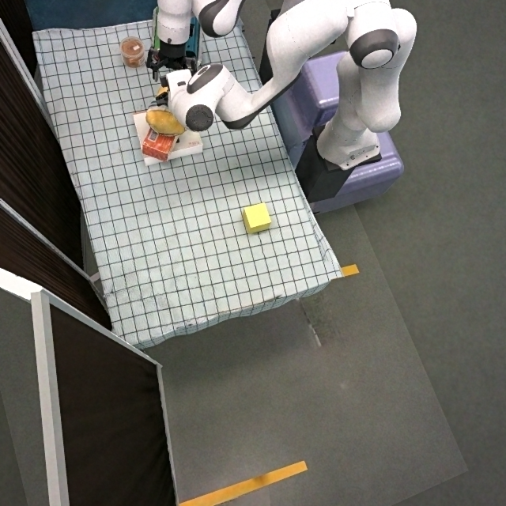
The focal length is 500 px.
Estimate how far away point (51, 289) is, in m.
1.224
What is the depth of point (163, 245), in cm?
159.6
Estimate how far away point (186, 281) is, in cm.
157.0
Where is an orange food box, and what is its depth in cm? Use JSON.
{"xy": [166, 145], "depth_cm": 158.5}
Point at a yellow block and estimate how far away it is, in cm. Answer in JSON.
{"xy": [253, 218], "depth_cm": 158.5}
